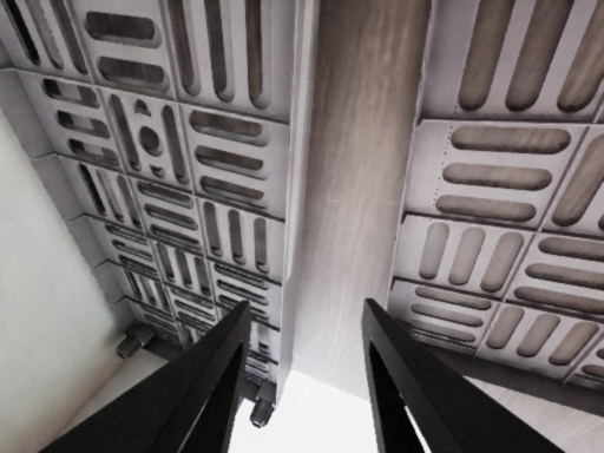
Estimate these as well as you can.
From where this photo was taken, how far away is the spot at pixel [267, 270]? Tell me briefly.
Somewhere near 20.7 cm.
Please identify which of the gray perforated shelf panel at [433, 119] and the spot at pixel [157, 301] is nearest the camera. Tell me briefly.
The gray perforated shelf panel at [433, 119] is closer.
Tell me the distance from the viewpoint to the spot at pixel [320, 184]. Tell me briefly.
About 19.4 cm from the camera.
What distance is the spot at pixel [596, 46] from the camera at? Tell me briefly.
Approximately 11.2 cm.
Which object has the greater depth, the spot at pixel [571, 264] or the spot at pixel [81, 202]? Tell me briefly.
The spot at pixel [81, 202] is more distant.
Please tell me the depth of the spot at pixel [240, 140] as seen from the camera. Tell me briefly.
About 15.2 cm from the camera.
